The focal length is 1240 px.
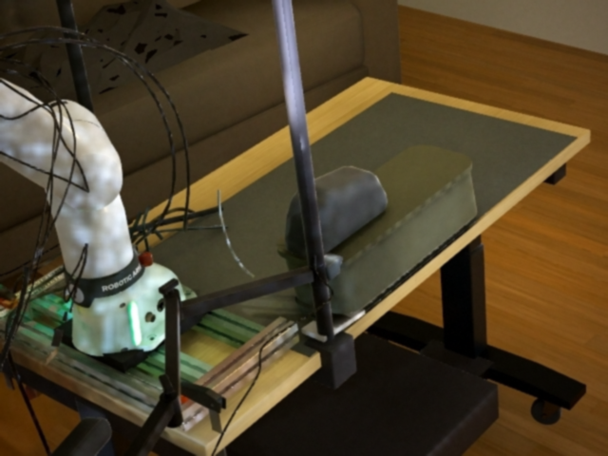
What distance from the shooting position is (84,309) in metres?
1.987

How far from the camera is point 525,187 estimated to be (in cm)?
245.5

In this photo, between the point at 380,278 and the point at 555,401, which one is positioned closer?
the point at 380,278

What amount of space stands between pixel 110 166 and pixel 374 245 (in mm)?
514

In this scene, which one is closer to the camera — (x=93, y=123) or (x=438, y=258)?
(x=93, y=123)

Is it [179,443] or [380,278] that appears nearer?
[179,443]

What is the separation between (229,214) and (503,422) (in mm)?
994

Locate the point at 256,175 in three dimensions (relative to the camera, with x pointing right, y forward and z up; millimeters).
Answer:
(-98, 2593, 110)

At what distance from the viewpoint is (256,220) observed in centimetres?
242.8

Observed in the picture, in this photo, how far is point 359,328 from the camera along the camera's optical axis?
2118mm

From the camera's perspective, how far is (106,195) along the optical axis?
1.810m

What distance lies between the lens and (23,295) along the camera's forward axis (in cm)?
157.3

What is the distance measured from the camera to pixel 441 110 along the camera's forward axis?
2.761m

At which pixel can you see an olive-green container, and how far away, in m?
[429, 218], 2.211 m

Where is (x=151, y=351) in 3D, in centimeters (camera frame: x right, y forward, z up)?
(-24.9, 202.6, -20.2)

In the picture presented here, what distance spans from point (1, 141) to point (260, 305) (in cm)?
59.0

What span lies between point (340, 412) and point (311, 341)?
2.420 ft

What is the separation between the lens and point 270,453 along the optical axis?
8.752ft
